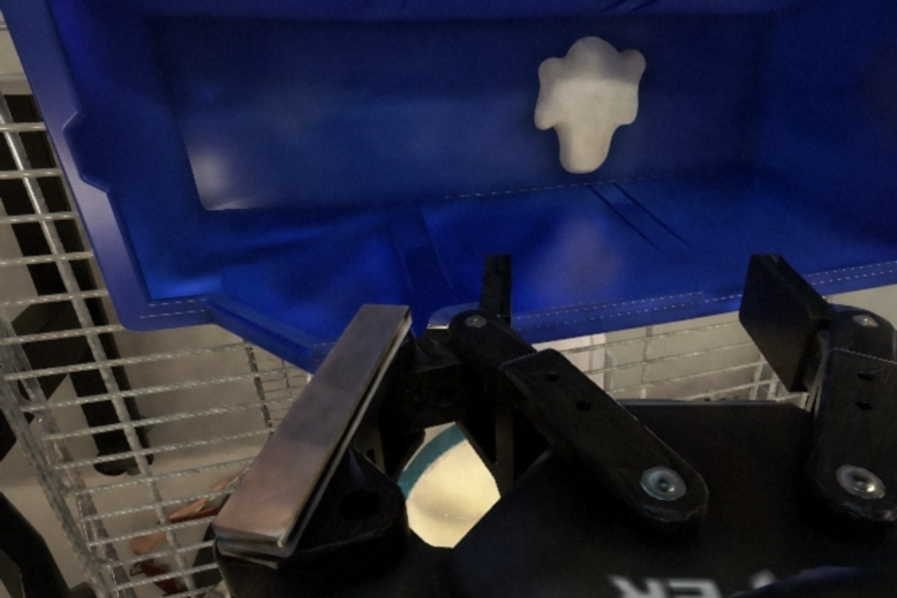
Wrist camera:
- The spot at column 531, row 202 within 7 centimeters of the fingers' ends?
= no
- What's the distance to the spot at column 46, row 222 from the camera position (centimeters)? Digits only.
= 26.9
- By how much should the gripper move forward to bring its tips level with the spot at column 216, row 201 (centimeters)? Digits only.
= 11.7
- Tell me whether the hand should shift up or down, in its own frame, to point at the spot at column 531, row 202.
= down
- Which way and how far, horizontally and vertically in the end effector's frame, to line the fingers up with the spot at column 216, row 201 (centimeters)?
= left: 18.2; down: 1.4
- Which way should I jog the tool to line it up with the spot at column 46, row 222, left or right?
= left
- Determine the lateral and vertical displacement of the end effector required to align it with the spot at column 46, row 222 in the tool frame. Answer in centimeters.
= left: 25.7; down: 1.9
